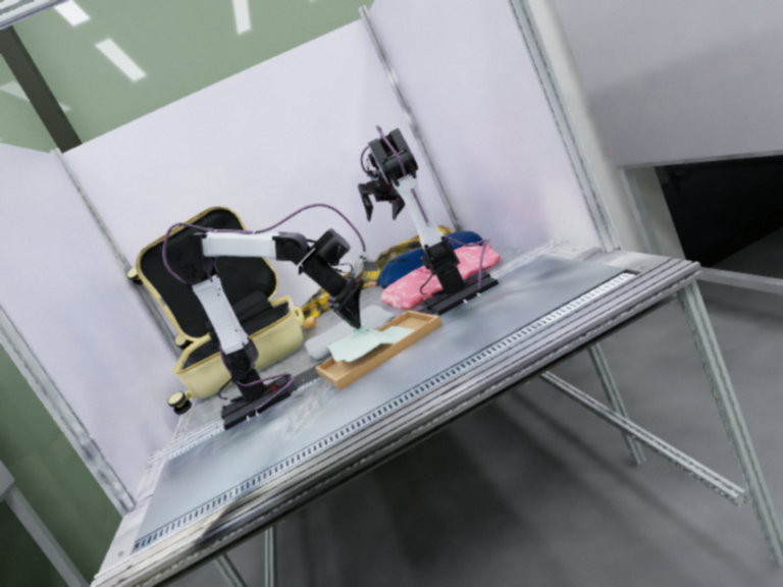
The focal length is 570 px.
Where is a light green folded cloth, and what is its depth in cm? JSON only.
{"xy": [357, 338], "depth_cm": 142.4}
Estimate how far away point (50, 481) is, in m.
2.355
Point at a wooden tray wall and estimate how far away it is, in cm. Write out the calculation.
Location: (434, 323)
Edges: (340, 382), (440, 319)
Size in the image = sqrt((440 - 340)**2 + (382 - 319)**2) = 118 px
Actual size ~ 29.0 cm
Depth = focal length * actual size / size in the image = 570 * 29.0 / 118 = 140.1 cm
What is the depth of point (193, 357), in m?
2.031
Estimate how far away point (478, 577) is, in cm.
165.7
